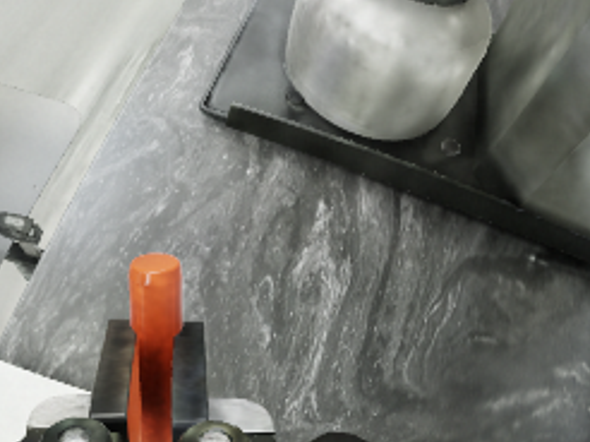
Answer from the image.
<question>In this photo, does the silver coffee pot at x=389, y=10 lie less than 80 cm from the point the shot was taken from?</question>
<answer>Yes.</answer>
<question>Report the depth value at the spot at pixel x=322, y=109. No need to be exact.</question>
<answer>42 cm.</answer>
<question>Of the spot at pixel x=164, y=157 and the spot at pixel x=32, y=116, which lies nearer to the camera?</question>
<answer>The spot at pixel x=164, y=157.</answer>
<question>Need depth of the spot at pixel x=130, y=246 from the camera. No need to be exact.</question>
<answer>35 cm.</answer>
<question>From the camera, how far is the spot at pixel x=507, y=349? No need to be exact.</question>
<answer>39 cm.</answer>
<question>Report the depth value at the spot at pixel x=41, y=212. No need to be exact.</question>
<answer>124 cm.</answer>
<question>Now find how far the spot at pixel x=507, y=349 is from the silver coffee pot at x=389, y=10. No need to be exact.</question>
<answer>27 cm.</answer>
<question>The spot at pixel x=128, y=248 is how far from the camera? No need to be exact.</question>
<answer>35 cm.</answer>
